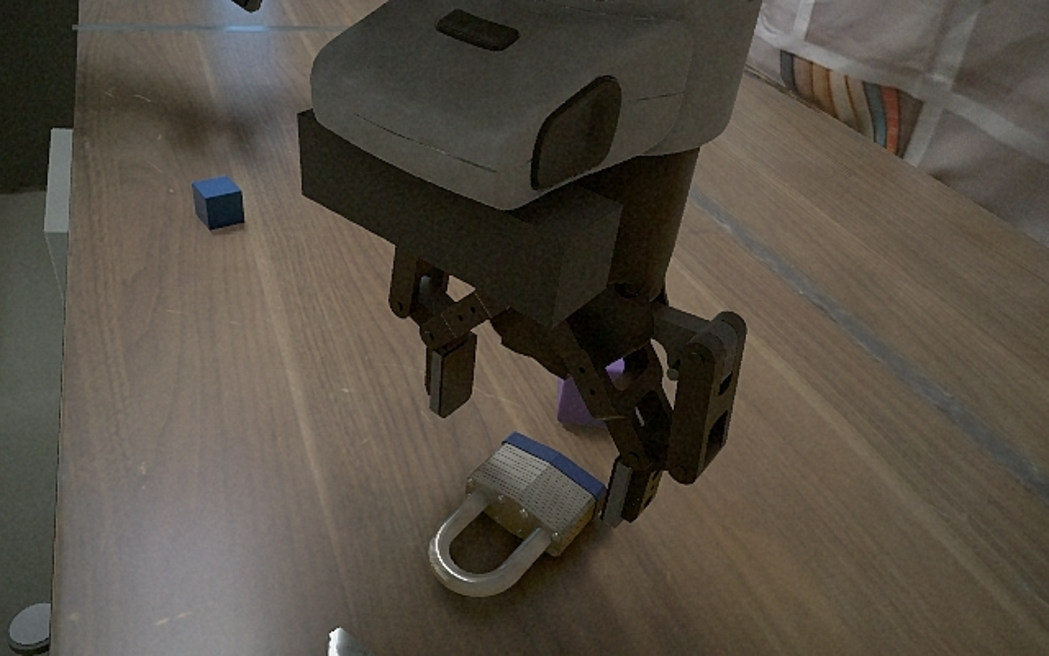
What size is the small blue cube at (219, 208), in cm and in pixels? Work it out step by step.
Real span: about 3.4 cm
Endpoints: (214, 179), (223, 227)
Span in the image = sqrt((223 - 214)^2 + (227 - 179)^2) = 49 px
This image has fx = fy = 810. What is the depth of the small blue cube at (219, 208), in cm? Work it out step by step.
Distance from the camera = focal length * real span / span in the image = 810 * 3.4 / 49 = 56.2 cm
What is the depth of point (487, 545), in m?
0.364
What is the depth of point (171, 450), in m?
0.387
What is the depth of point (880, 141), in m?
0.846
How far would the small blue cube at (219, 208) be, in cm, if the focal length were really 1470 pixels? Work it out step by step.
Distance from the camera = focal length * real span / span in the image = 1470 * 3.4 / 49 = 102.0 cm
